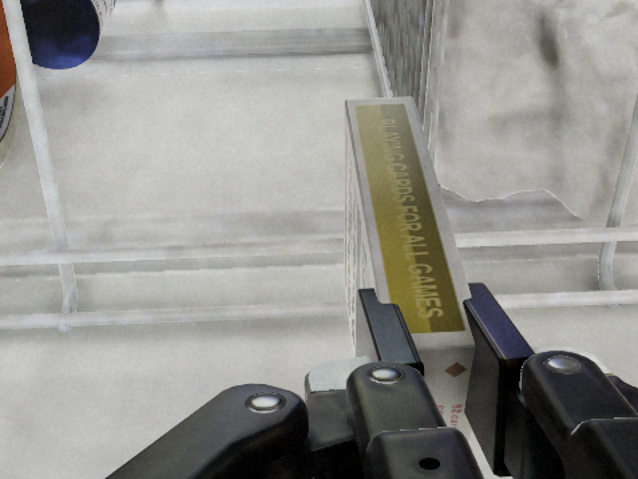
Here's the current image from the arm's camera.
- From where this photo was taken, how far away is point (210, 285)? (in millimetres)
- Its depth is about 315 mm.
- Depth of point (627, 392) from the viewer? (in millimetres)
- Maybe 131 mm.
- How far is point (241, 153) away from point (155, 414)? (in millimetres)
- Straight line: 161 mm.
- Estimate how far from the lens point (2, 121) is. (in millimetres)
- About 372 mm.
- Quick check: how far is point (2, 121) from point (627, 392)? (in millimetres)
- It's about 314 mm.
